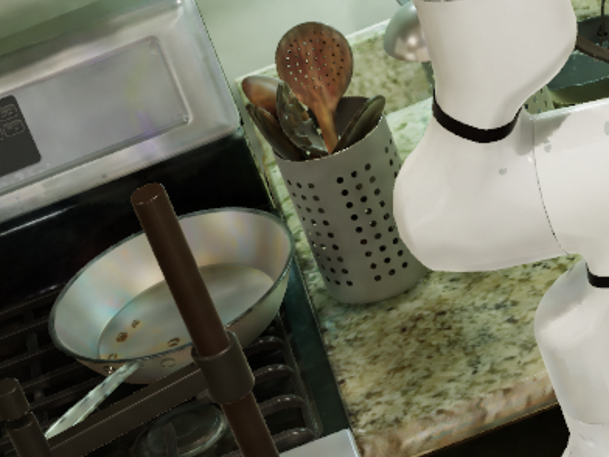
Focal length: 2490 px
<question>Need depth of the perforated wooden spoon at pixel (x=339, y=76) from the camera. I need it in feet.</question>
<answer>8.3 feet.</answer>
<question>How far apart, point to point, are the dark wooden utensil at pixel (x=269, y=126) and the spot at pixel (x=395, y=282) in feet?</question>
<answer>0.7 feet.</answer>
<question>Determine the distance from the perforated wooden spoon at pixel (x=339, y=76) to the dark wooden spoon at pixel (x=372, y=114). I need it in feet.</question>
<answer>0.3 feet.</answer>
<question>Pick the nearer of the dark wooden spoon at pixel (x=372, y=114) and the spot at pixel (x=370, y=76).</question>
<answer>The dark wooden spoon at pixel (x=372, y=114).</answer>
<question>Estimate depth: the dark wooden utensil at pixel (x=269, y=126). I need it in feet.</question>
<answer>8.0 feet.</answer>
<question>distance camera the spot at pixel (x=27, y=48)
I need it in feet.</question>
<answer>8.7 feet.</answer>
<question>Find the depth of the spot at pixel (x=174, y=36). I need it in feet.</question>
<answer>8.7 feet.</answer>
